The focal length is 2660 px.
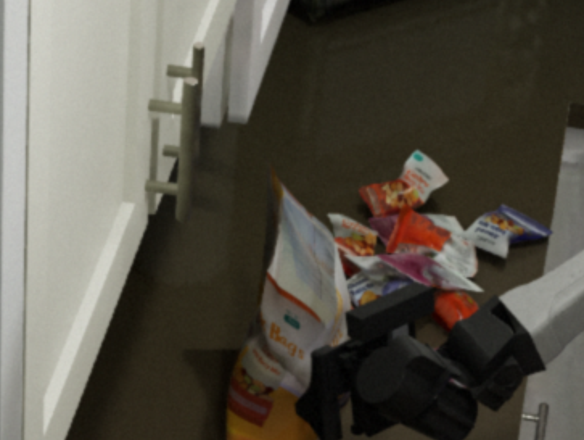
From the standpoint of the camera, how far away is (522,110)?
3.51 m

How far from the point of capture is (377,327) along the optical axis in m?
2.54

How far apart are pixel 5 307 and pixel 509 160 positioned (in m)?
1.81

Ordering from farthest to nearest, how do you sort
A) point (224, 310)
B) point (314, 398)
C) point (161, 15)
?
point (224, 310), point (314, 398), point (161, 15)

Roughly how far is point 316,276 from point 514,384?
43.3cm

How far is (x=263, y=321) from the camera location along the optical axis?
2768 millimetres

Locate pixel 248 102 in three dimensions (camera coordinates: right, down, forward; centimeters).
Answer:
(-4.3, -11.5, 260.6)

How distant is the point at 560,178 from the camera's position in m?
3.64

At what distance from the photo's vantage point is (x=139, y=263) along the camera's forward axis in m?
3.17

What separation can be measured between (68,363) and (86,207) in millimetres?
115

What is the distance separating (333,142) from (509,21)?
1.382 feet

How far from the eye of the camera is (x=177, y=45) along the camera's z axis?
2.23m

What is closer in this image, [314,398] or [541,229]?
[314,398]

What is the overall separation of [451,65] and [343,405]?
900mm

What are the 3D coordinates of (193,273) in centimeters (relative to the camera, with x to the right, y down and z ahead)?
(-11.6, 6.3, 315.8)

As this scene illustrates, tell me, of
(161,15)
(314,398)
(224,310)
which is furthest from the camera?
(224,310)

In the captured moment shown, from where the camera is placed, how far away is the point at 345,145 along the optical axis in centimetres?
341.2

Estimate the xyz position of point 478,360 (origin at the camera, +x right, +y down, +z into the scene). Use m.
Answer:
(0.176, 0.132, 2.504)

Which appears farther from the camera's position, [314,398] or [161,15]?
[314,398]

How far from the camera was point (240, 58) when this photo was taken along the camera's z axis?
2.58 metres

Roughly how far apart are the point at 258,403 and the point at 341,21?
38.49 inches

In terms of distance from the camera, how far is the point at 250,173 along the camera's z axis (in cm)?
334.4
